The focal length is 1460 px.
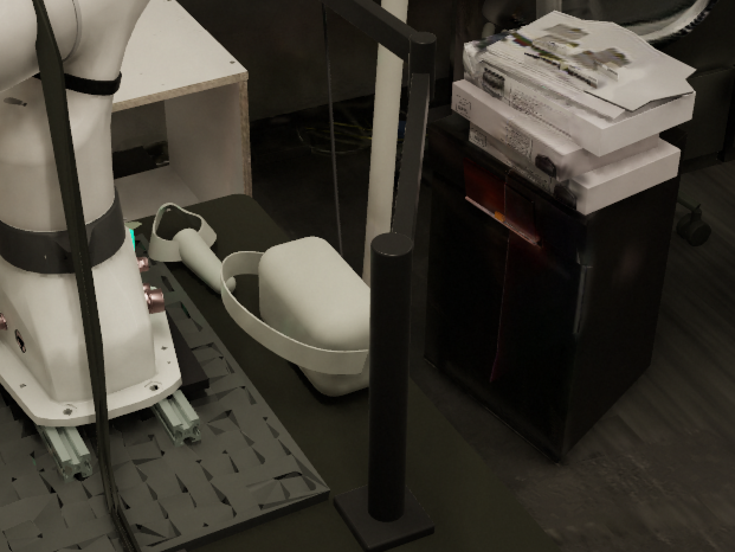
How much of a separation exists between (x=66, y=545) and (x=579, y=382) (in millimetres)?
1416

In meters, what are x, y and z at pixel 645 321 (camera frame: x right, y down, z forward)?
(0.508, 0.083, 2.656)

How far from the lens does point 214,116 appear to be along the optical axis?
2077 millimetres

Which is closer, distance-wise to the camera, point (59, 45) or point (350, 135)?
point (59, 45)

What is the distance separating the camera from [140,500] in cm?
125.3

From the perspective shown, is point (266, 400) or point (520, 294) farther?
point (520, 294)

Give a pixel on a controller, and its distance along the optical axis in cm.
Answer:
[198, 249], 153.2 cm

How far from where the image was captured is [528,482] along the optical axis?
252.7 centimetres

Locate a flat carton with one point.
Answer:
(559, 153)

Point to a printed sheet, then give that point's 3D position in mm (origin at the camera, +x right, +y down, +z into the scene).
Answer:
(627, 75), at (410, -316, 2292)

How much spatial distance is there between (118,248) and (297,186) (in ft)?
6.59

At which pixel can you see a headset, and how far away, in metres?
(329,322), 1.329 metres

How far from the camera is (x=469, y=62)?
237.8 cm

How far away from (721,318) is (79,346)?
6.259 ft

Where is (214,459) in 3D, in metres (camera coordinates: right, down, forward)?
(-0.136, 0.162, 1.294)

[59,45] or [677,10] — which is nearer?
[59,45]

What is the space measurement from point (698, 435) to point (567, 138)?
69.1 cm

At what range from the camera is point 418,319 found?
291.1 cm

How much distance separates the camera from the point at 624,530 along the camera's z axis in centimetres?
243.6

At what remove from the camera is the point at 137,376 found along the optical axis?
4.303 feet

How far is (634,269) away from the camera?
250.6 centimetres

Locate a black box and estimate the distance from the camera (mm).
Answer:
(561, 280), 2375 mm
